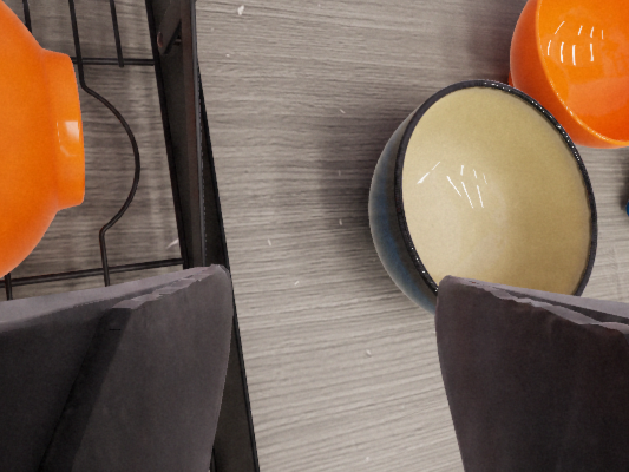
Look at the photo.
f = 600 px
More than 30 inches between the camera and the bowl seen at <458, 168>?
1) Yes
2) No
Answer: 2
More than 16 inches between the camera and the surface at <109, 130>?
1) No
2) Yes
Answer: 1
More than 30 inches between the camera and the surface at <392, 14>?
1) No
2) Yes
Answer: 1
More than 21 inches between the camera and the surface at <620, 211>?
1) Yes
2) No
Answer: 2
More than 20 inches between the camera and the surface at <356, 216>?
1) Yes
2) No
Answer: 2
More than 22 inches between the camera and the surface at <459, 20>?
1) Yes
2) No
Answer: 2
